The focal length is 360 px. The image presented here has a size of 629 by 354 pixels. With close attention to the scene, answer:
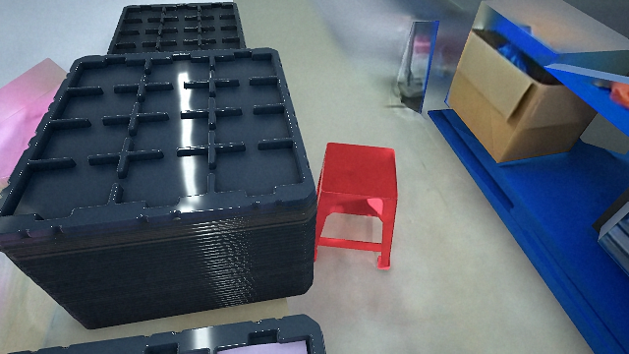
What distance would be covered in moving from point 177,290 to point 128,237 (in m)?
0.134

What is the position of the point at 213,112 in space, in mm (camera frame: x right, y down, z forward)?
(-145, -92, 513)

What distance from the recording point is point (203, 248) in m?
0.429

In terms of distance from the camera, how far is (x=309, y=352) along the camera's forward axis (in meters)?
0.396

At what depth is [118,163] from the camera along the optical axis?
44.6 cm

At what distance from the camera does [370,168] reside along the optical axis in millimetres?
1335

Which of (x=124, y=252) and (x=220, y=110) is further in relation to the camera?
(x=220, y=110)

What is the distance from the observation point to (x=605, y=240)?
131.9 centimetres

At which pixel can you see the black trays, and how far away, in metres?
[298,279], 0.529 metres

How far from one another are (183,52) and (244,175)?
32.7 centimetres

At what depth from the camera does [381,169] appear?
1333 millimetres

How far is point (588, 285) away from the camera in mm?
1373

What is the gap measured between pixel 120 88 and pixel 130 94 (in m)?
0.017

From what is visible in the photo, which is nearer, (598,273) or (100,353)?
(100,353)

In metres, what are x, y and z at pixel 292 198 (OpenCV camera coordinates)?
(-0.025, 0.024, 0.404)

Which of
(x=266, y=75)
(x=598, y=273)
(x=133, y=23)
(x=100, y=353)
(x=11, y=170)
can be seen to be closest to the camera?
(x=100, y=353)

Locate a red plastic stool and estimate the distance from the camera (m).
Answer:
(369, 176), 1.305 m

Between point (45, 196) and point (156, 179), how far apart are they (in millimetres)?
119

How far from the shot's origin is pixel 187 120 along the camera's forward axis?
514mm
